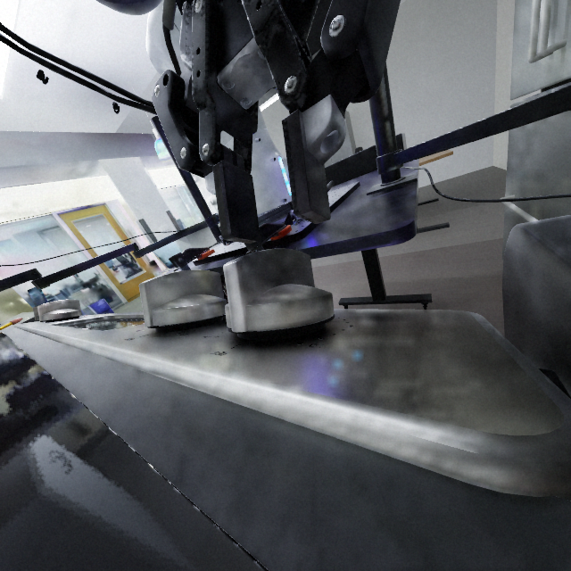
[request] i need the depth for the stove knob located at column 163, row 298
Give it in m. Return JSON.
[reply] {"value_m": 0.128}
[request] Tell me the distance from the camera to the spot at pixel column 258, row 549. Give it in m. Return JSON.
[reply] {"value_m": 0.026}
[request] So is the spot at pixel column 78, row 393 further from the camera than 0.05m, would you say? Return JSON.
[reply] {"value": true}
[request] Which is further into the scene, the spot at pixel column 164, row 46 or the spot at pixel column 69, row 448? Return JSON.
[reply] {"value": "spot at pixel column 164, row 46"}
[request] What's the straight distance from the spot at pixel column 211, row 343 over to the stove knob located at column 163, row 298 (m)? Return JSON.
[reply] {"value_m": 0.063}
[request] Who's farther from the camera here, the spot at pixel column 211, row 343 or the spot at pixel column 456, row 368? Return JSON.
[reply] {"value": "spot at pixel column 211, row 343"}
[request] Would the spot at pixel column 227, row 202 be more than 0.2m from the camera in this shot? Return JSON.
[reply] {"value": false}
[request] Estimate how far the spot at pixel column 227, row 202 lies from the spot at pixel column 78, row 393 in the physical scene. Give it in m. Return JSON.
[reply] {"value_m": 0.097}
